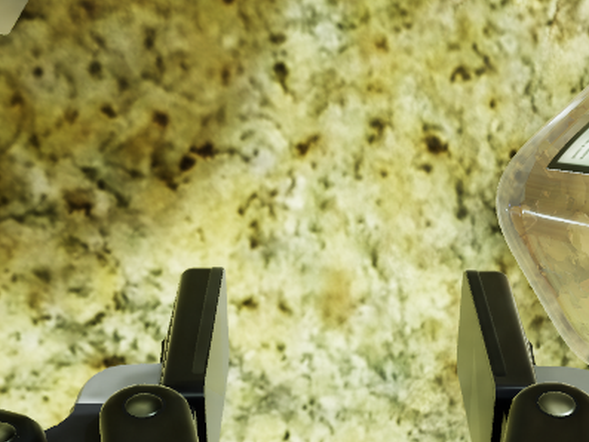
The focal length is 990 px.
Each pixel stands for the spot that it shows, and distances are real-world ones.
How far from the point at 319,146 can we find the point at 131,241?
0.258 ft

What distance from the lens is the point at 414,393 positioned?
0.403m

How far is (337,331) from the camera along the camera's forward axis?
384 millimetres

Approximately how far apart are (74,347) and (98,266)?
0.029m

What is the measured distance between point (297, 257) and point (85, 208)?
0.268 ft

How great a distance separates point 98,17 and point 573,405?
0.241m

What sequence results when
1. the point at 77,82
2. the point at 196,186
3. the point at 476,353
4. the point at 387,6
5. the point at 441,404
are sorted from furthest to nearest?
the point at 441,404 > the point at 387,6 > the point at 196,186 > the point at 77,82 > the point at 476,353

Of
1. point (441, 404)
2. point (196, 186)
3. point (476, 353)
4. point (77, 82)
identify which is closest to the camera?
point (476, 353)

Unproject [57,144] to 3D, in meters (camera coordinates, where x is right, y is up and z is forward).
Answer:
(-0.078, 0.025, 0.330)

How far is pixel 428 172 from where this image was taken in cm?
39.2

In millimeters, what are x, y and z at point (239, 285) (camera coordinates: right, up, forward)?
(-20, -24, 364)

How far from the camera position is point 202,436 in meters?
0.146

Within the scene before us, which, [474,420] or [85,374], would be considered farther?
[85,374]

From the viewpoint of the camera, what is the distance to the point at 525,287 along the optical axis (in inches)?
16.56

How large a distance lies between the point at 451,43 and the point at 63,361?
189 mm

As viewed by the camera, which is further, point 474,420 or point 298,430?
point 298,430

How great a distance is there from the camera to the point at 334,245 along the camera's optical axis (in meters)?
0.379

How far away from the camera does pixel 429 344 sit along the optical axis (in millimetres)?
403

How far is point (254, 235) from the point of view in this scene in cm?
36.4

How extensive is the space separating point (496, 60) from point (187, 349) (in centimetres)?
28.0

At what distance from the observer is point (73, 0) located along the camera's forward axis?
12.83 inches

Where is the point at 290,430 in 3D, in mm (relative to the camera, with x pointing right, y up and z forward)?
(-2, -80, 381)

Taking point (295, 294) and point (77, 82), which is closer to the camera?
point (77, 82)
